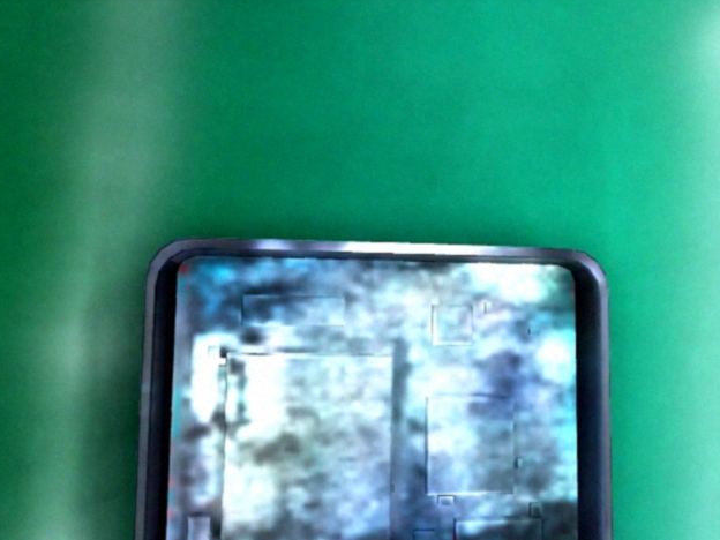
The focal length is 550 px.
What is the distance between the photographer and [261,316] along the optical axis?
9.1 cm

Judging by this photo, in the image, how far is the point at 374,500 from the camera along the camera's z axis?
0.294 feet

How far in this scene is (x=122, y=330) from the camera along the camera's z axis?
102 millimetres

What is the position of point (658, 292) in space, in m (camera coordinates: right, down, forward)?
(0.061, 0.005, 0.113)

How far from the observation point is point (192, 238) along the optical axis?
0.289 feet

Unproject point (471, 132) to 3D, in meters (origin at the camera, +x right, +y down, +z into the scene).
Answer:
(0.022, -0.028, 0.112)

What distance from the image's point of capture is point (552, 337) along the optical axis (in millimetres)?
97

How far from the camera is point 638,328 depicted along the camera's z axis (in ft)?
0.369

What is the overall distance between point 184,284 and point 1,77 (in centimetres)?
5.5

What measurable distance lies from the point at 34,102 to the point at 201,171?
3.3 centimetres

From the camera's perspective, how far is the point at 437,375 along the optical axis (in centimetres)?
9.5

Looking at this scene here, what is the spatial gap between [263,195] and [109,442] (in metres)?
0.053

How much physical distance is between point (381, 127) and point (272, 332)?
4.7cm

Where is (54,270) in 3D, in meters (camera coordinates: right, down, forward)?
(-0.056, 0.000, 0.102)

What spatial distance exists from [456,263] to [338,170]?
0.100 ft

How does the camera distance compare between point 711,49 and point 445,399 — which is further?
point 711,49

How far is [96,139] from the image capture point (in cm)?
10.4

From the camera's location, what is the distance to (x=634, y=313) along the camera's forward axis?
0.369 ft

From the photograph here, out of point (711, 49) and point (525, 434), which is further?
point (711, 49)

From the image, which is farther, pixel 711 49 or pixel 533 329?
pixel 711 49

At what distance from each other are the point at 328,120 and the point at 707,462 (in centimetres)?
10.2
